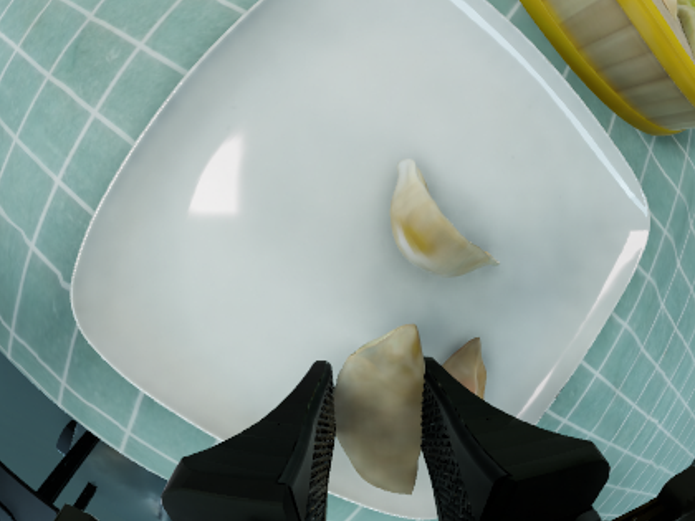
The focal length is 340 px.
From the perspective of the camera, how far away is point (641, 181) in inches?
6.57

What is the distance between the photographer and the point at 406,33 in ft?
0.422

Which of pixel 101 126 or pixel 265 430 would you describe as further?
pixel 101 126

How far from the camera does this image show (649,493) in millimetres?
246

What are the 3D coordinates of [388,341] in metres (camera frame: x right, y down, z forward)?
(0.011, 0.022, 0.090)

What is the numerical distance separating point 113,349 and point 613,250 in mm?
255

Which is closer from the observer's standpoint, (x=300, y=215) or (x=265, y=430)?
(x=265, y=430)

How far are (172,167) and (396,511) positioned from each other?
19.7 cm

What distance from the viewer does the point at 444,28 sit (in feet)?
0.423

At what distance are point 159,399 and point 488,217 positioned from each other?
6.62 inches

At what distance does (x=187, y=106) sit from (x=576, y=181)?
0.630 ft

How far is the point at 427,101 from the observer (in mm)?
136

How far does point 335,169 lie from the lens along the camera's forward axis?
13.5 cm

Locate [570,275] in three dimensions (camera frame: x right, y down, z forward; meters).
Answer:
(0.122, 0.009, 0.159)

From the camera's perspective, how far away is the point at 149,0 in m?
0.116

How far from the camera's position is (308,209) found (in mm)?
136
